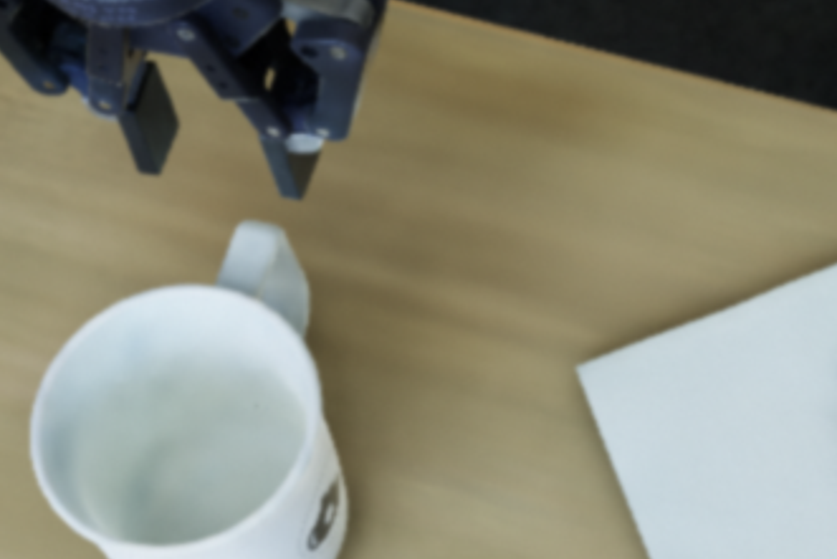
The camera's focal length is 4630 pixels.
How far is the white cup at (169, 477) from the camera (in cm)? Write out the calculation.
Actual size ≈ 8.9 cm
Endpoints: (81, 534), (318, 382)
Apparent size = sqrt((318 - 81)^2 + (534 - 382)^2) = 282 px
Depth = focal length * actual size / apparent size = 4630 * 8.9 / 282 = 146.1 cm
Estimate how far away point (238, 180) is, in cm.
161.6
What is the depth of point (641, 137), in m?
1.59
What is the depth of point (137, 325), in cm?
150.4
